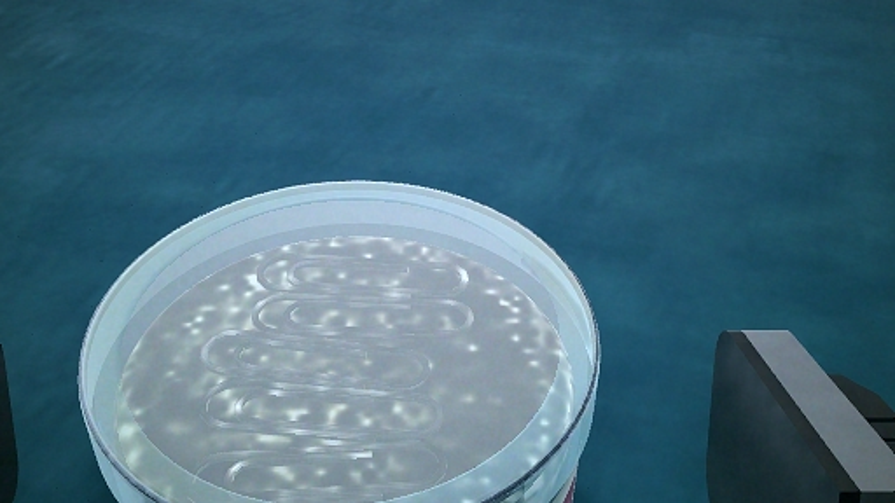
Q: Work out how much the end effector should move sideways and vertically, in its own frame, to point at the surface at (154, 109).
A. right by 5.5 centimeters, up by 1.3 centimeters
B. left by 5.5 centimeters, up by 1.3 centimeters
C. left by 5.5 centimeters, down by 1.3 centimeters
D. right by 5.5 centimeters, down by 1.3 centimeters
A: B
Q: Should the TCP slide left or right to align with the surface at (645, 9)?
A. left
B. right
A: B
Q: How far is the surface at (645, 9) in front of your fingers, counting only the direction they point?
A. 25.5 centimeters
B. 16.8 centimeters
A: B
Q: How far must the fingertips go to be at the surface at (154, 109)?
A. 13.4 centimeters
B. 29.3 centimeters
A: A
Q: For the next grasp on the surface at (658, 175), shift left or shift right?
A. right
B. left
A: A
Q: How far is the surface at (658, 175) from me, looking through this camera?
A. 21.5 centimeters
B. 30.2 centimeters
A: A
